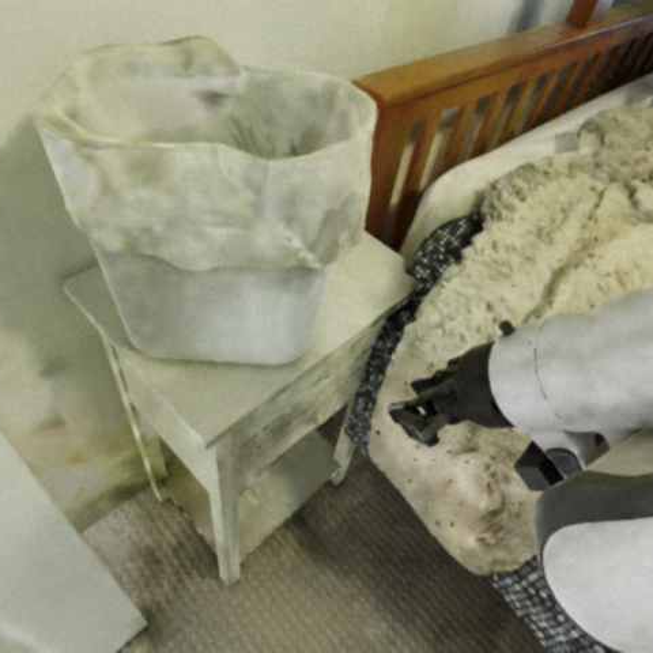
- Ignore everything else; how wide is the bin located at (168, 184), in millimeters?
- 246 millimeters
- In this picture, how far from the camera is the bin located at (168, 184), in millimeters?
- 375 millimeters
